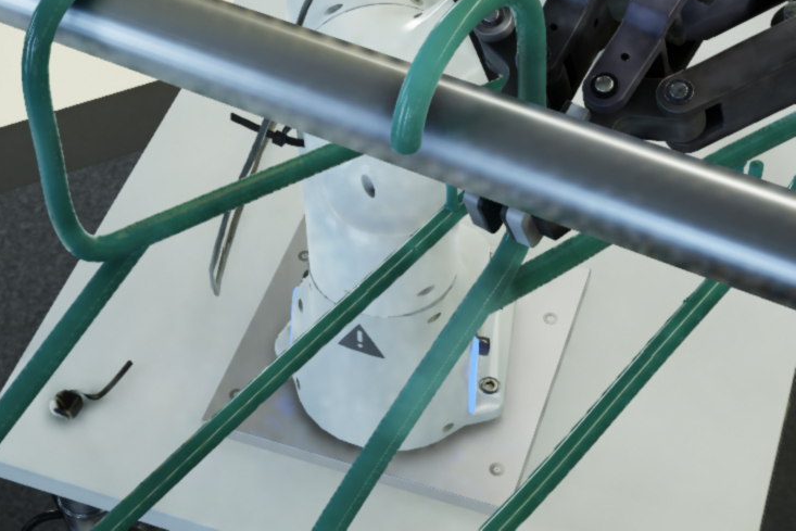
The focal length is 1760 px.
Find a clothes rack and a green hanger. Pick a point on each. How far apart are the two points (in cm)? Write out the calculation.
Clothes rack: at (679, 212), depth ≈ 39.5 cm
Green hanger: at (398, 421), depth ≈ 47.3 cm
Offset across the image ≈ 8.3 cm
Depth offset = 47.3 − 39.5 = 7.8 cm
Straight-line distance = √(offset across the image² + depth offset²) = √(8.3² + 7.8²) = 11.4 cm
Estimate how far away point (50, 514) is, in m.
1.729
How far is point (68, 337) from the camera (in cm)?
52.9
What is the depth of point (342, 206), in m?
1.078
